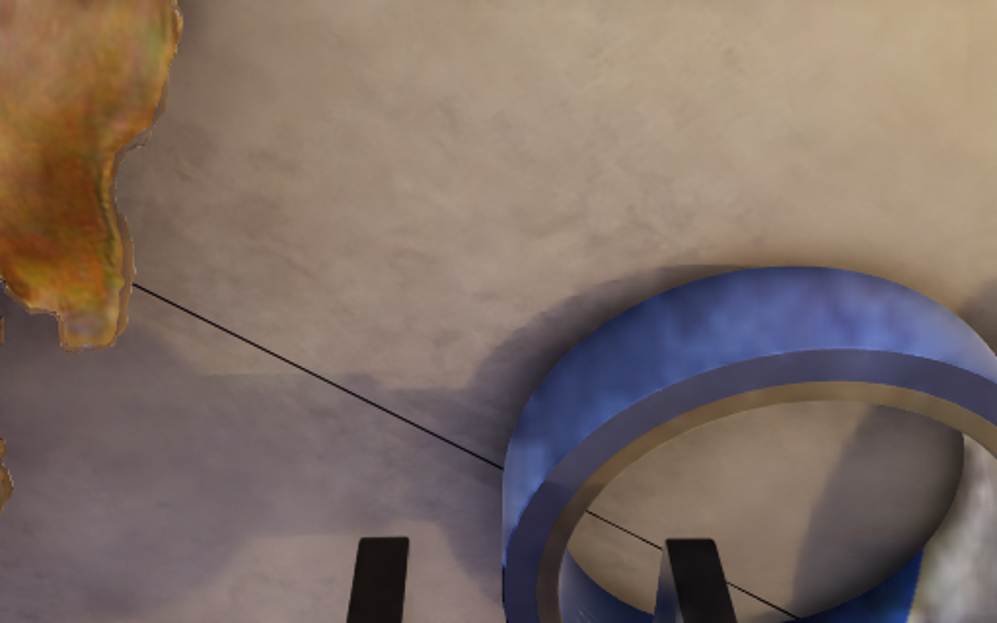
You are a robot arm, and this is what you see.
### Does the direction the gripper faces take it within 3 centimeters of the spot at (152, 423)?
No.

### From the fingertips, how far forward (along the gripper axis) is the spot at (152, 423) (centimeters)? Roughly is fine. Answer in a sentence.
The spot at (152, 423) lies ahead of the gripper tips, along the gripper axis, by 3 centimeters.

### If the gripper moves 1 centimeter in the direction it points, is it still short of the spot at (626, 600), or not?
Yes.

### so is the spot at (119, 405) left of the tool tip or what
Yes.

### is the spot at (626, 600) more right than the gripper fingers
Yes.

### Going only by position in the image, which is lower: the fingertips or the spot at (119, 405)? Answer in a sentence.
The fingertips are lower in the image.

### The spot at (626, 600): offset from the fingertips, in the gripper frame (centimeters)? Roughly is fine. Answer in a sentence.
The fingertips will meet the spot at (626, 600) after a gripper-frame move of 2 centimeters right, 4 centimeters down and 3 centimeters forward.

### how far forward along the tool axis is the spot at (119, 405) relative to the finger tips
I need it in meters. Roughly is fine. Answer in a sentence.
The approach depth from the fingertips to the spot at (119, 405) is about 0.03 meters.

